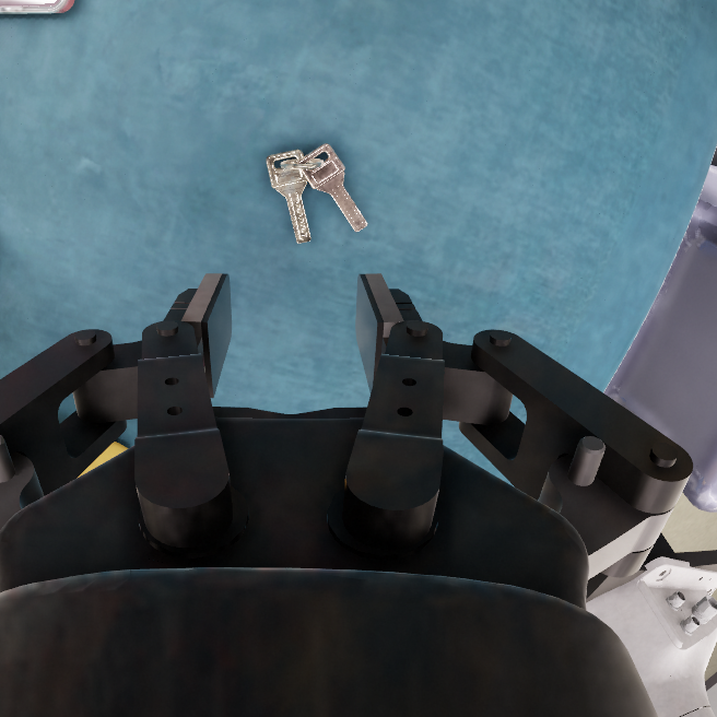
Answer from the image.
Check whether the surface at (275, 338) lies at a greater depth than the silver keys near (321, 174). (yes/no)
Yes.

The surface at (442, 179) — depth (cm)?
Looks like 22.8 cm.

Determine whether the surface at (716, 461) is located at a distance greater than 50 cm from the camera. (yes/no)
No.

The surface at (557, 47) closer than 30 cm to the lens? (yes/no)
Yes.

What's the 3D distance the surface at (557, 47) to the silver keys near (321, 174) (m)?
About 0.131 m, straight-line.

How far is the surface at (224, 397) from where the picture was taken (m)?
Around 0.274 m.

